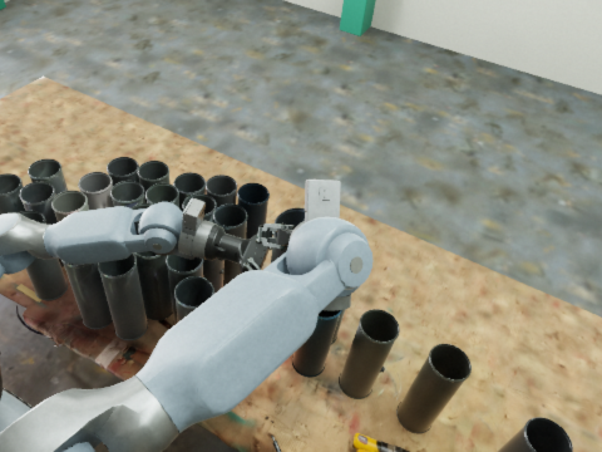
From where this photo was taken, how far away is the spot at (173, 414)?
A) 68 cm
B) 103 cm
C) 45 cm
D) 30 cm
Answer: C
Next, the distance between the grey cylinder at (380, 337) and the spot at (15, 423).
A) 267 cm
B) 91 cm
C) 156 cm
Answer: B
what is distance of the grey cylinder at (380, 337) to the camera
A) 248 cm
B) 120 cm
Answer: B
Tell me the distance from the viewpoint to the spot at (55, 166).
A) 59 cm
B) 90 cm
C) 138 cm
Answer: C
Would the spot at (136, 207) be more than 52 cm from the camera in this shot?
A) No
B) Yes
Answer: B
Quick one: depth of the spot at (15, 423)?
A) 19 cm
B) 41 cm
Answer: B
